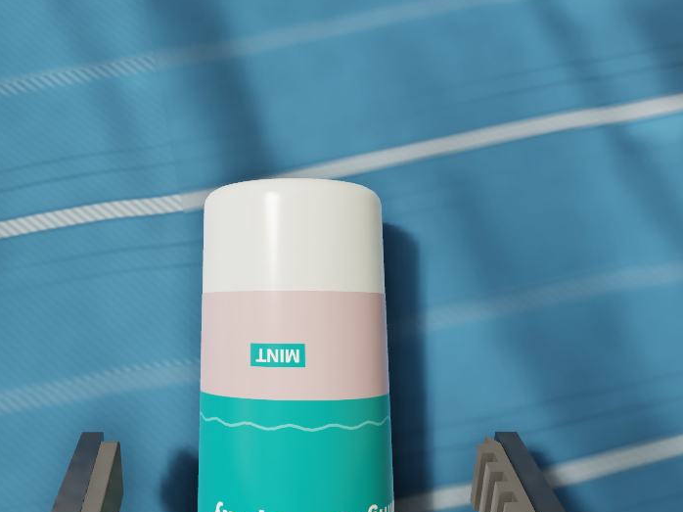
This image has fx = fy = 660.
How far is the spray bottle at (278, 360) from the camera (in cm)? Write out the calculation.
Actual size ≈ 3.2 cm
Edges: (200, 360), (388, 360)
Size in the image = 388 - 200 = 188 px
Distance = focal length · actual size / size in the image = 660 · 3.2 / 188 = 11.2 cm
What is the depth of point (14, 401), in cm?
13.6
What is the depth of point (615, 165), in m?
0.146
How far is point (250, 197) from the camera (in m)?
0.113
